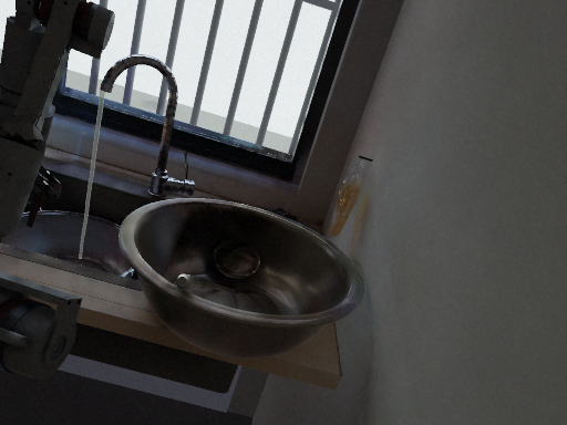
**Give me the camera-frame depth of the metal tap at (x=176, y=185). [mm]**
1053 millimeters

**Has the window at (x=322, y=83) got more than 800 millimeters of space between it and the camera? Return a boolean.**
true

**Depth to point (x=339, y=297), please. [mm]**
679 millimeters

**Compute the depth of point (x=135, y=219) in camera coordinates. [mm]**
640 millimeters

